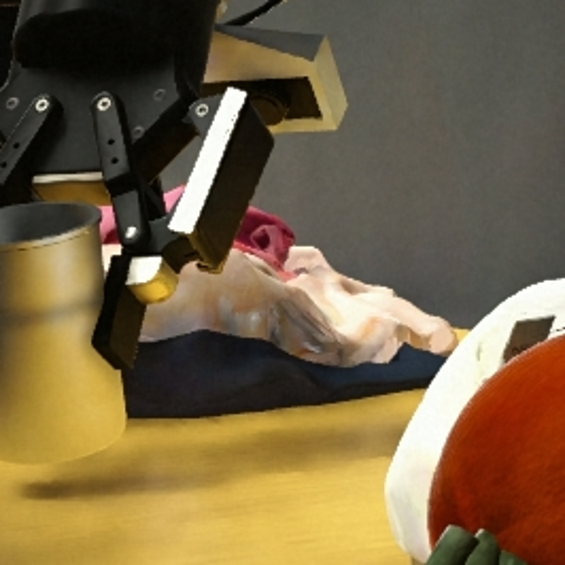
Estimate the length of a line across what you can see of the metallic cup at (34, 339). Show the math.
Physical size ≈ 9.8 cm
Opposite edges: (17, 203), (50, 462)
Size in pixels = √((50 - 17)² + (462 - 203)²) = 261 px
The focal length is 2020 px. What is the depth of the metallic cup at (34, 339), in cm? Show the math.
Distance from the camera = focal length · physical size / size in pixels = 2020 · 9.8 / 261 = 75.8 cm
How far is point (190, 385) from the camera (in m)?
0.923
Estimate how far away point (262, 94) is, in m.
0.839
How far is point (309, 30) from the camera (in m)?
1.723
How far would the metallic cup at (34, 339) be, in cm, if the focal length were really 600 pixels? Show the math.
Distance from the camera = focal length · physical size / size in pixels = 600 · 9.8 / 261 = 22.5 cm
